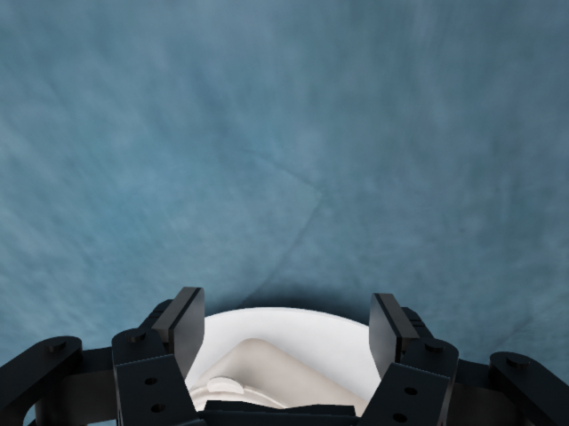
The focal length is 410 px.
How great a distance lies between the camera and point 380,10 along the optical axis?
0.511 feet

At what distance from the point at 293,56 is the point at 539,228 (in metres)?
0.144

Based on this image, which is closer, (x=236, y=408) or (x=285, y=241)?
(x=236, y=408)

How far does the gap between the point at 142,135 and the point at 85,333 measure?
16.8 cm

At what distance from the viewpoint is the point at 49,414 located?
0.101 metres

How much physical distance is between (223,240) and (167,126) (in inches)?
2.71

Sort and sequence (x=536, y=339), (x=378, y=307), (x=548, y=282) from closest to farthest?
(x=378, y=307) → (x=548, y=282) → (x=536, y=339)

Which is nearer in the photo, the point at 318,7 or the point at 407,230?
the point at 318,7

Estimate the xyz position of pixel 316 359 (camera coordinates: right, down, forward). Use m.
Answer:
(0.021, 0.096, 0.270)

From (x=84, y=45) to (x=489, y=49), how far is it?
0.539 feet

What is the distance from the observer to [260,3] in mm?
159

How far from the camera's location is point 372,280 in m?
0.233

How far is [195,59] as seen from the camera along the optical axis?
6.83 inches

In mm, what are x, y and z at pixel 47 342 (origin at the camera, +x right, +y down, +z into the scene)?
(-59, 32, 103)

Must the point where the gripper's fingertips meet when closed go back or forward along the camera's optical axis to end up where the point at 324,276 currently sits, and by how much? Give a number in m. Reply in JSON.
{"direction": "forward", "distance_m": 0.082}

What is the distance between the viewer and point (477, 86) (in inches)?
6.60

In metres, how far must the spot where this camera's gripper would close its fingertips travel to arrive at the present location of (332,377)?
0.149

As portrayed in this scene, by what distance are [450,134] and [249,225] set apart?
0.353ft

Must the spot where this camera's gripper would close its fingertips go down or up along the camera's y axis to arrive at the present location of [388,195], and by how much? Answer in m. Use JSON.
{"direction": "up", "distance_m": 0.047}

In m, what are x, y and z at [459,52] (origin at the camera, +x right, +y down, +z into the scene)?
(0.068, -0.063, 0.161)

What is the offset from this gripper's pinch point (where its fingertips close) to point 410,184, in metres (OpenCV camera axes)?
(0.059, -0.052, 0.043)

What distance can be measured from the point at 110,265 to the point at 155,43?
13.7cm

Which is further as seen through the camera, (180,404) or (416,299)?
(416,299)

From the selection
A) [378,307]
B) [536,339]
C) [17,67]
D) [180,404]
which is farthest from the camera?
[536,339]

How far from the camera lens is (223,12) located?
162mm

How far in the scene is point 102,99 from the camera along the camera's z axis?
0.618 ft

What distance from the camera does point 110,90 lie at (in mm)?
185
